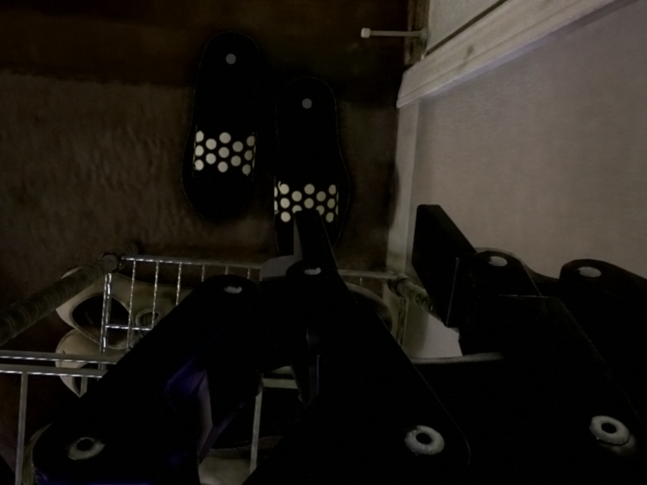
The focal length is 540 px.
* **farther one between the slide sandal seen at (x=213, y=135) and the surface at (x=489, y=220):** slide sandal seen at (x=213, y=135)
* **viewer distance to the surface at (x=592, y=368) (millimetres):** 89
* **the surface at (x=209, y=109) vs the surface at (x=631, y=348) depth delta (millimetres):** 684
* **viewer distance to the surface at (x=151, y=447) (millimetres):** 80
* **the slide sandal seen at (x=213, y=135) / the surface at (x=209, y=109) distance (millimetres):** 56
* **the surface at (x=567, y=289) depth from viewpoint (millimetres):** 126
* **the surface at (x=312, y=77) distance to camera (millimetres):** 825
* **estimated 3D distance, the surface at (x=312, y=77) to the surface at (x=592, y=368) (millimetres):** 788
